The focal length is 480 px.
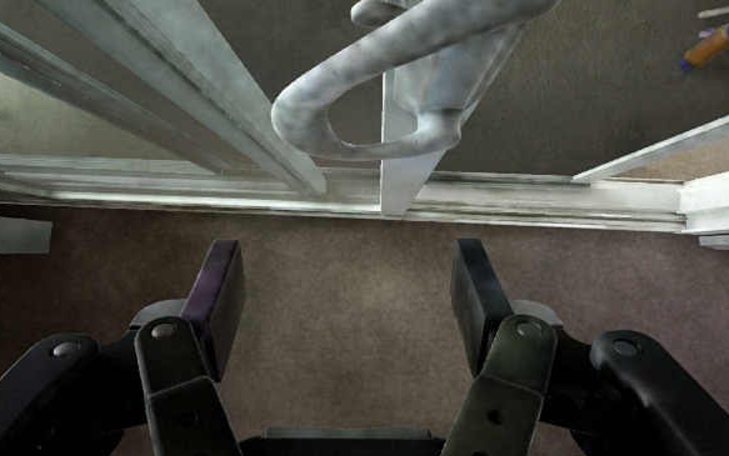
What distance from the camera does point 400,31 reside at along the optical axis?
0.372 feet

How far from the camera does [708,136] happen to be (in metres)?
0.70

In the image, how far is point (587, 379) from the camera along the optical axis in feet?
0.33

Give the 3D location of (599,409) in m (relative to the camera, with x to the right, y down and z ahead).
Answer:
(0.050, 0.038, 0.103)

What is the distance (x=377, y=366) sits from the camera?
1197mm

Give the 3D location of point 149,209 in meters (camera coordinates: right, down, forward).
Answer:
(-0.568, -0.049, 1.262)

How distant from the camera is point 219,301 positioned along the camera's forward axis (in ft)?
0.39

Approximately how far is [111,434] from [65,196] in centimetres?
123.2

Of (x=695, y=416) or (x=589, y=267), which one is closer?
(x=695, y=416)

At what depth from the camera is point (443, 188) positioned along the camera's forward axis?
46.78 inches

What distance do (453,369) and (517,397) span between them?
1.17 meters

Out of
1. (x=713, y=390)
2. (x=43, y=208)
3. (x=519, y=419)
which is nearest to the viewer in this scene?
(x=519, y=419)

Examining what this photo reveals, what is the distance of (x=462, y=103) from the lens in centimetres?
24.2

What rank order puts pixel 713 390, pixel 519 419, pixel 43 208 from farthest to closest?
pixel 43 208 → pixel 713 390 → pixel 519 419

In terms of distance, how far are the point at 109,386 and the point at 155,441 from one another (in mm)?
31

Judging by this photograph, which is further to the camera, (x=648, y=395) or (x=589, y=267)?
(x=589, y=267)

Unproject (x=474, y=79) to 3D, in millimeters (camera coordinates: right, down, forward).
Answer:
(47, -64, 208)

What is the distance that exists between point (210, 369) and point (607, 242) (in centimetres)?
124.3

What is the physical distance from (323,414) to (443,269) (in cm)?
46.7

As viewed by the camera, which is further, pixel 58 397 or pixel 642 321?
pixel 642 321

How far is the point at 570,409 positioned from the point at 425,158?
1.208 feet

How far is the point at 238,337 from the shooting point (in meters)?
1.21

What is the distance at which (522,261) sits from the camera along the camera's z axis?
1.20 meters
